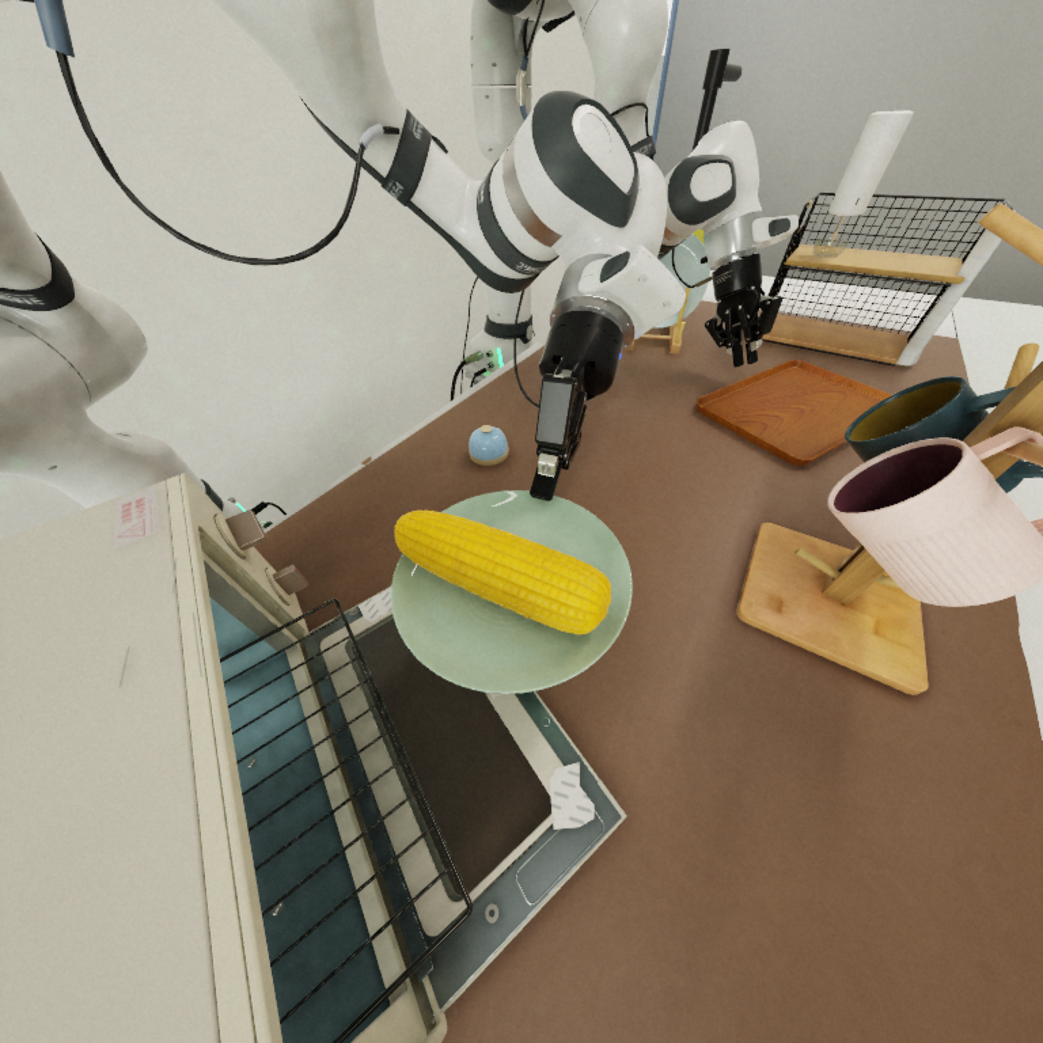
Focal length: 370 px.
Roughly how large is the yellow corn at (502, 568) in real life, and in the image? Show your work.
Real size: about 16.9 cm
Opposite edges: (395, 526), (608, 610)
Apparent size = sqrt((608 - 395)^2 + (610 - 526)^2) = 229 px
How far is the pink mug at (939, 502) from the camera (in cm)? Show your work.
Real size: about 12.0 cm
Opposite edges: (930, 438), (954, 606)
Apparent size = sqrt((954 - 930)^2 + (606 - 438)^2) = 170 px
Depth = focal length * real size / apparent size = 370 * 12.0 / 170 = 26.1 cm
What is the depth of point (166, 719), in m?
0.162
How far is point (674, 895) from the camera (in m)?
0.263
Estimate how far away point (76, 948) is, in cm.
11.7
